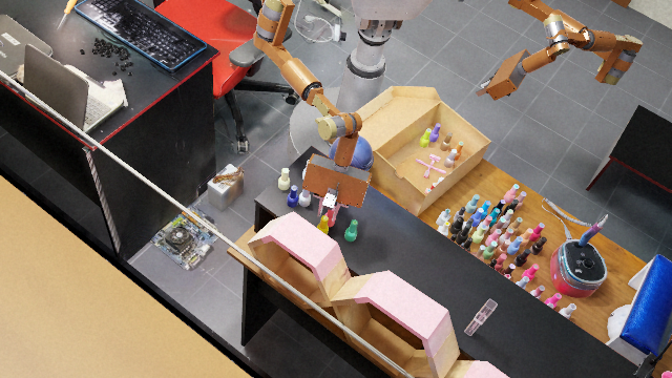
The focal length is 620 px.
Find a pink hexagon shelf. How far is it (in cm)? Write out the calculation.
Pixel: (264, 250)
Edge pixels: (263, 227), (343, 285)
Apparent size = √((343 − 263)² + (285 − 227)²) = 99 px
Actual size ≈ 26.8 cm
Depth = focal length × actual size / apparent size = 620 × 26.8 / 99 = 167.8 cm
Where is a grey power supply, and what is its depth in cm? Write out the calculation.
Pixel: (218, 196)
Edge pixels: (208, 203), (243, 171)
Apparent size = √((243 − 208)² + (203 − 171)²) = 47 px
Actual size ≈ 22.2 cm
Depth = focal length × actual size / apparent size = 620 × 22.2 / 47 = 292.9 cm
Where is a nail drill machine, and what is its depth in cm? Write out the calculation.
Pixel: (582, 267)
Edge pixels: (557, 289), (596, 247)
Apparent size = √((596 − 557)² + (289 − 247)²) = 57 px
Actual size ≈ 17.3 cm
Depth = focal length × actual size / apparent size = 620 × 17.3 / 57 = 188.2 cm
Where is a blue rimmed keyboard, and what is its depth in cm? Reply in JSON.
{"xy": [149, 39], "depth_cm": 223.8}
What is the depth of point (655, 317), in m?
1.66
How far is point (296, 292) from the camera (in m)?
1.65
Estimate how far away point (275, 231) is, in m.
1.56
